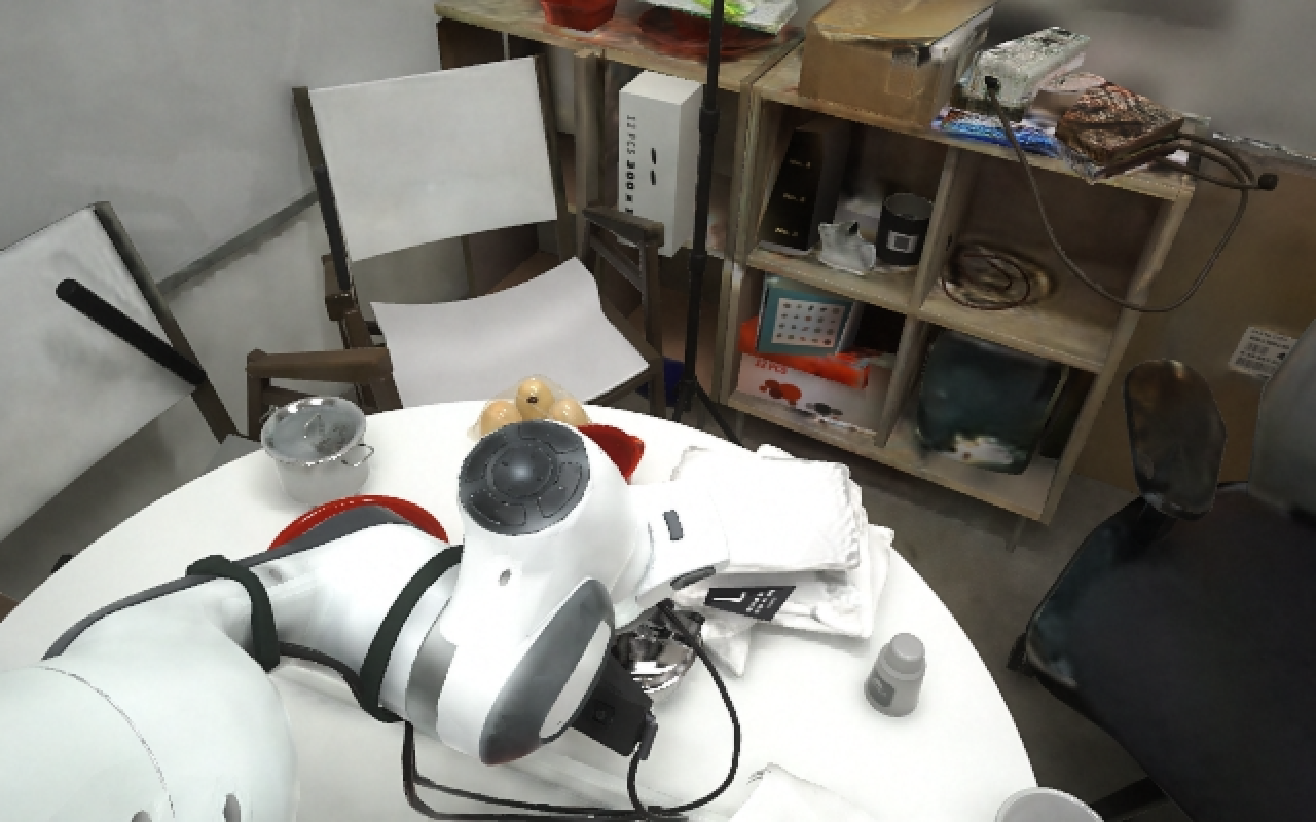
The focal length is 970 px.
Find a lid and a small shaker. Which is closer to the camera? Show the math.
Lid: pixel (309, 432), depth ≈ 95.2 cm
Small shaker: pixel (899, 699), depth ≈ 80.4 cm
Depths: 80.4 < 95.2
Answer: small shaker
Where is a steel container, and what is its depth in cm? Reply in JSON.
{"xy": [332, 486], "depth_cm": 95.5}
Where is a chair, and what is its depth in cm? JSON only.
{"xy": [383, 144], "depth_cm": 171.6}
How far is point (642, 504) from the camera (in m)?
0.627
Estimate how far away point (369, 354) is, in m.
1.322
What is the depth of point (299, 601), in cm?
48.7
